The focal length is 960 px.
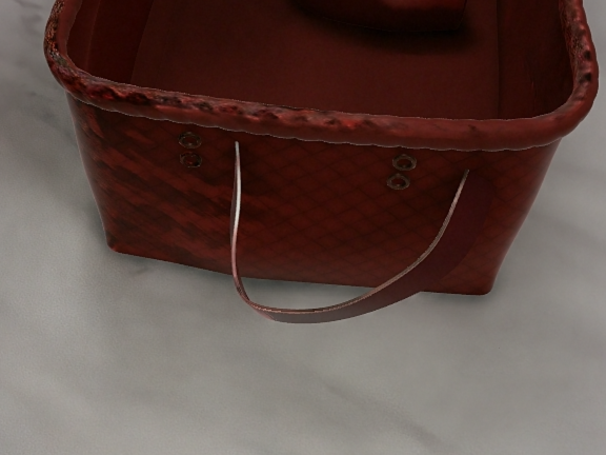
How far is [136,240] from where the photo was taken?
1.838 feet

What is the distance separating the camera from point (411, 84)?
65.7 centimetres

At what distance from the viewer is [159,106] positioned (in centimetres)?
43.8

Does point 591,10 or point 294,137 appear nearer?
point 294,137

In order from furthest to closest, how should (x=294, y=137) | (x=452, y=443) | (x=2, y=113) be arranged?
(x=2, y=113), (x=452, y=443), (x=294, y=137)

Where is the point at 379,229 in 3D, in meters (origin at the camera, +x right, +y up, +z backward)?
(0.040, -0.001, -0.505)

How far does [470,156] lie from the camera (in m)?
0.452

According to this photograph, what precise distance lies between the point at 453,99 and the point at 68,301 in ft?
0.944

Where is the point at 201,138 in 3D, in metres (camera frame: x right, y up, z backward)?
(-0.049, 0.043, -0.460)

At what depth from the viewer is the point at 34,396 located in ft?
1.726

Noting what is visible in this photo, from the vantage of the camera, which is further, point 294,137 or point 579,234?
point 579,234

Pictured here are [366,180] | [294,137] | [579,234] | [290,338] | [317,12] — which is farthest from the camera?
[317,12]

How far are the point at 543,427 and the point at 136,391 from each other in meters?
0.224

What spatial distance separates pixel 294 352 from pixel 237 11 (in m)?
0.276

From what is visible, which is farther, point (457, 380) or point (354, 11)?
point (354, 11)

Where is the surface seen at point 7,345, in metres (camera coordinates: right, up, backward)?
(-0.169, -0.068, -0.543)

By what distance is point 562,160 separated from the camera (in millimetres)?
629

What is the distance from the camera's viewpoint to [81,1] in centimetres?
48.7

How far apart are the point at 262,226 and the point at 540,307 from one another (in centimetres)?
17.6

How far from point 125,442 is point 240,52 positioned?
11.49 inches

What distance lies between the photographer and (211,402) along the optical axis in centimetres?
52.7

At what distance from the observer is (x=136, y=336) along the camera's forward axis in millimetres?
549

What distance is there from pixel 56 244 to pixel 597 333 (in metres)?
0.326
